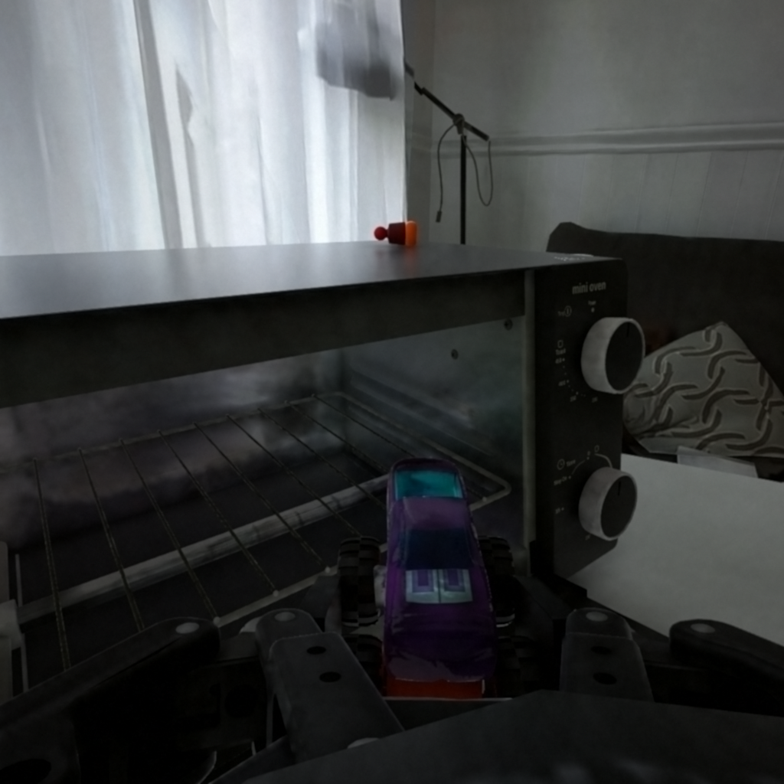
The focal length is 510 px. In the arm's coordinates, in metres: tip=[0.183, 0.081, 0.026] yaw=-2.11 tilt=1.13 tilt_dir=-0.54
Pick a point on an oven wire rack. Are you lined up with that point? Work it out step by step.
Oven wire rack: pixel (257, 603)
Where the gripper would land, going straight down: below the picture
Error right in the picture ≈ -0.063 m
Error up in the picture ≈ 0.038 m
Picture right, in the arm's axes = (cos(yaw), sin(yaw)) = (cos(-2.11), sin(-2.11)) = (-0.513, -0.858)
Picture up, in the arm's axes = (-sin(yaw), cos(yaw)) = (0.858, -0.513)
Move = error right × picture right + error up × picture up = -0.063 × (-0.513, -0.858) + 0.038 × (0.858, -0.513) = (0.065, 0.035) m
New position = tip + move = (0.183, 0.081) + (0.065, 0.035) = (0.248, 0.116) m
Distance to move = √(0.065² + 0.035²) = 0.074 m
Lined up (within 0.02 m)? 0.074 ≥ 0.02, so no
